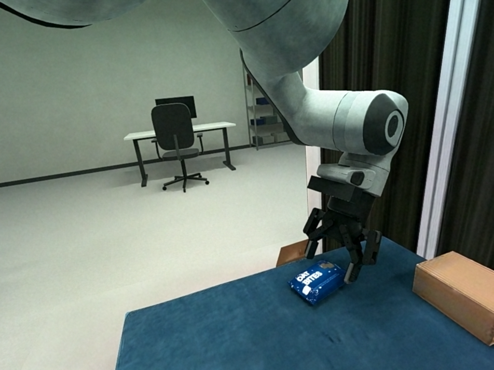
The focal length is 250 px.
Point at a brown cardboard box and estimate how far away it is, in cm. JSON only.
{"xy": [466, 286], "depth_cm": 36.7}
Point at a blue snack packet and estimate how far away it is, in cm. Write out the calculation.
Pixel: (321, 283)
Endpoints: (309, 266), (329, 294)
Size in the image = √((329 − 309)² + (294 − 266)²) = 34 px
Actual size ≈ 6.4 cm
Depth = focal length × actual size ÷ size in the image = 250 × 6.4 ÷ 34 = 47.1 cm
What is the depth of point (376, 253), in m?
0.419
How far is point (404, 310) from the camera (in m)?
0.404
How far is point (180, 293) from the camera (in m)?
1.504
